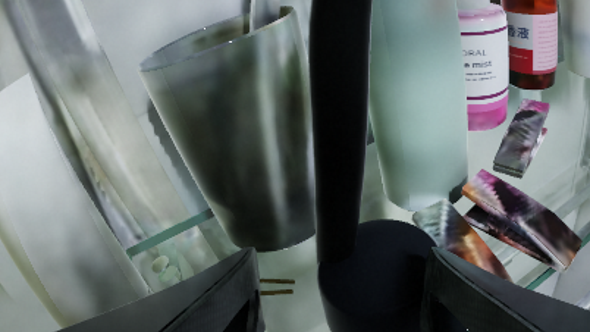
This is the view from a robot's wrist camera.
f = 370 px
### Sideways adjustment for the white paper cup located at (586, 0)? A rough figure will do.
7 in to the right.

### Compute the up-down displacement of the white paper cup located at (586, 0) from the gripper's pointing axis in the tool frame. A rough figure will do.
4 in up.

### How long is a straight line from the fingertips to the small amber bottle located at (526, 37)? A rough figure will do.
8 in.

### How far do I need to slide sideways to line up with the hair clip located at (530, 119)? A rough figure will do.
4 in to the right.

### Tell me the sideways distance I'd have to cover to line up with pixel (388, 193). A rough figure will do.
1 in to the right.

